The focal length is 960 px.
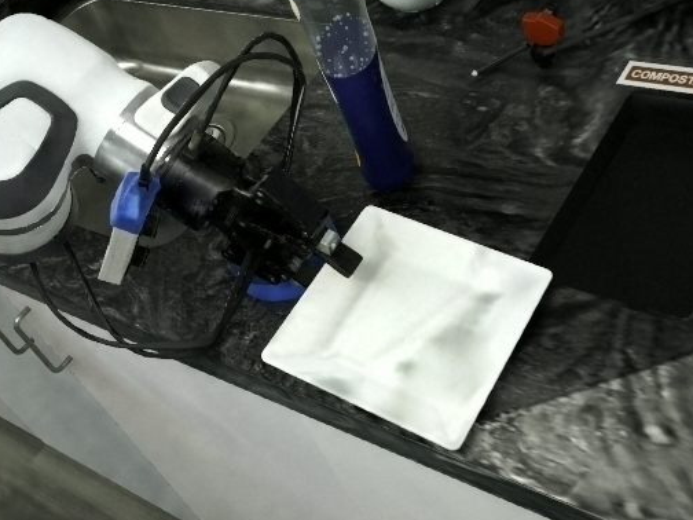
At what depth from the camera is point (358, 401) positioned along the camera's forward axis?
0.753 m

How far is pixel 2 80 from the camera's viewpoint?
74.5cm

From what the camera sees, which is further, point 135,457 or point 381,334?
point 135,457

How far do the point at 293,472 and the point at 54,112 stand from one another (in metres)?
0.493

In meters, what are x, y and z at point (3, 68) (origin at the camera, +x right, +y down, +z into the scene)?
(-0.272, -0.152, 0.747)

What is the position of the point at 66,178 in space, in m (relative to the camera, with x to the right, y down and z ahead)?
(-0.226, -0.066, 0.766)

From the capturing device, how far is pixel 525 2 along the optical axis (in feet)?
3.560

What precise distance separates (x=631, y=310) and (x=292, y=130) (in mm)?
309

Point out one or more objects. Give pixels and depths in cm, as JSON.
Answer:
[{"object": "small clamp", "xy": [543, 32], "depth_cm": 95.9}, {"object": "white rectangular dish", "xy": [435, 355], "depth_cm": 78.4}]

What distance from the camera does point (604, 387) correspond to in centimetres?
73.2

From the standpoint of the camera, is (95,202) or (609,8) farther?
(95,202)

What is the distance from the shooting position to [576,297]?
794 mm

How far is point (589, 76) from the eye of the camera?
969 millimetres

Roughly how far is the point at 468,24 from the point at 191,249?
0.410m

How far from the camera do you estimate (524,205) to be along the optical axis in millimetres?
879

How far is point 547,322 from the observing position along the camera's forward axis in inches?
30.95

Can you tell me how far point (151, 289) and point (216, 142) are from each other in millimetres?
228

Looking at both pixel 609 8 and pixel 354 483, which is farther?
pixel 609 8
